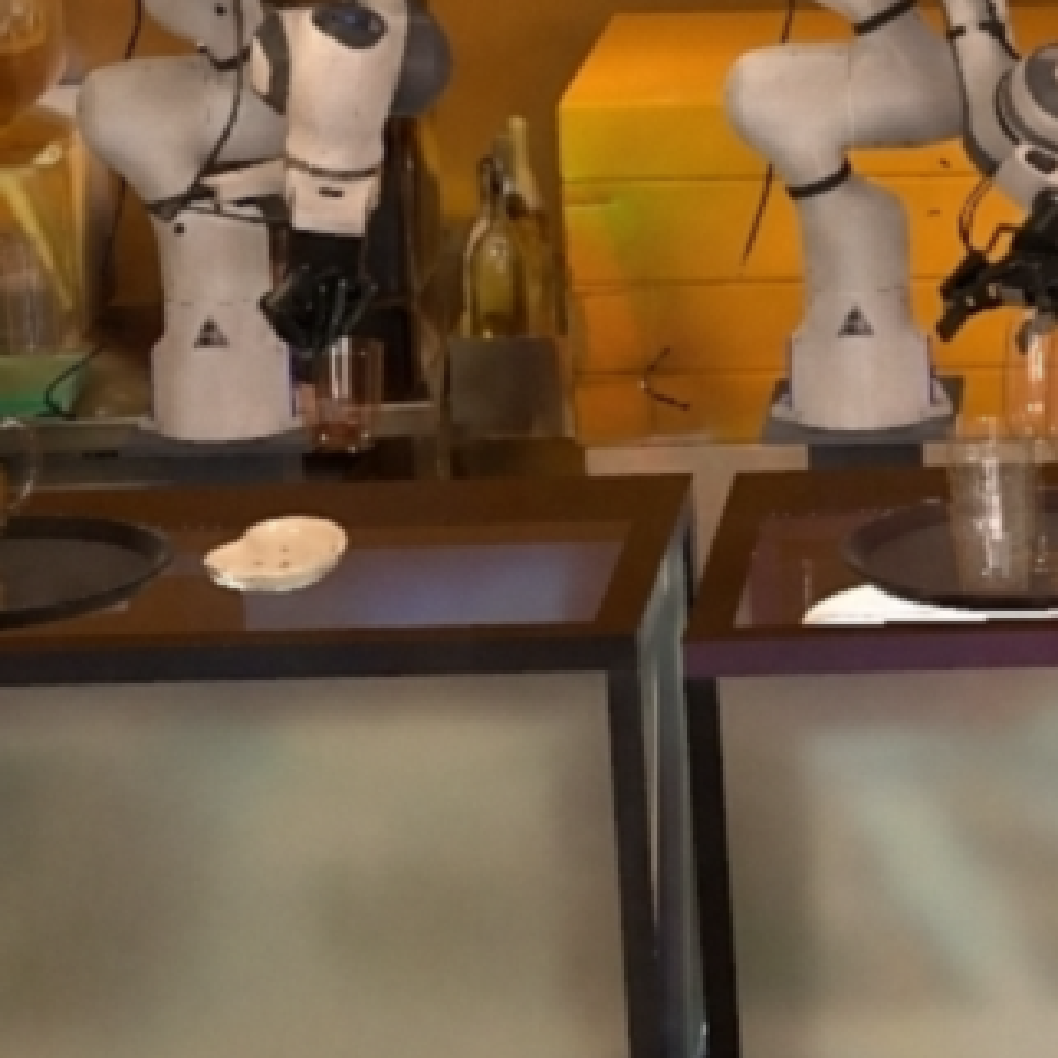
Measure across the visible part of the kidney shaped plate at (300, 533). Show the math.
Physical size ≈ 14.0 cm
Edge pixels: (203, 561), (344, 538)
Size in the image = sqrt((344 - 203)^2 + (561 - 538)^2) = 143 px
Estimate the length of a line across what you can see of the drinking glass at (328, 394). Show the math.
Physical size ≈ 7.3 cm
Edge pixels: (299, 394), (380, 394)
Size in the image = 380 - 299 = 81 px
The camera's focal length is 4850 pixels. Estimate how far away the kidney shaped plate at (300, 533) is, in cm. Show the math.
Depth = focal length * physical size / size in the image = 4850 * 14.0 / 143 = 474.8 cm
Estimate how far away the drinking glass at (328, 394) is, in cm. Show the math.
Depth = focal length * physical size / size in the image = 4850 * 7.3 / 81 = 437.1 cm
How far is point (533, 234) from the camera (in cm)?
569.0
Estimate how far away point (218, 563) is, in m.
4.503
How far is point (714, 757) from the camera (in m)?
4.327
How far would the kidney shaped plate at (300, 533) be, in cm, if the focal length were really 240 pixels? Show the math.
Depth = focal length * physical size / size in the image = 240 * 14.0 / 143 = 23.5 cm
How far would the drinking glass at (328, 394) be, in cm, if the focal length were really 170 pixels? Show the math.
Depth = focal length * physical size / size in the image = 170 * 7.3 / 81 = 15.3 cm
